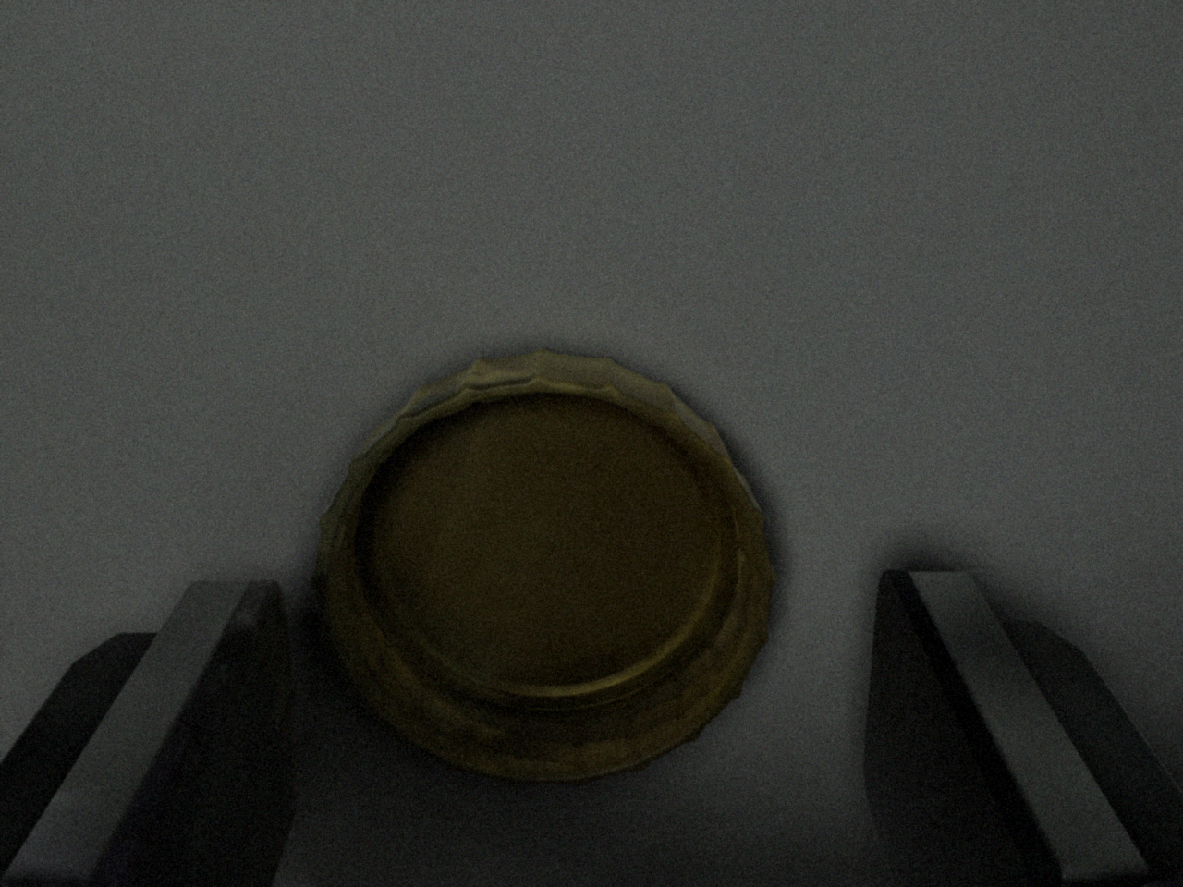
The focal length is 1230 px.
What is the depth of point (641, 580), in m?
0.12
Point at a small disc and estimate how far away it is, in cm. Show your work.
Pixel: (587, 519)
Opposite edges: (344, 680), (734, 467)
Size in pixels = sqrt((734 - 344)^2 + (680 - 467)^2) = 444 px
Actual size ≈ 4.0 cm
Distance = focal length * actual size / size in pixels = 1230 * 4.0 / 444 = 11.1 cm
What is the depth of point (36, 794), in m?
0.08
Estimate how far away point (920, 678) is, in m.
0.09
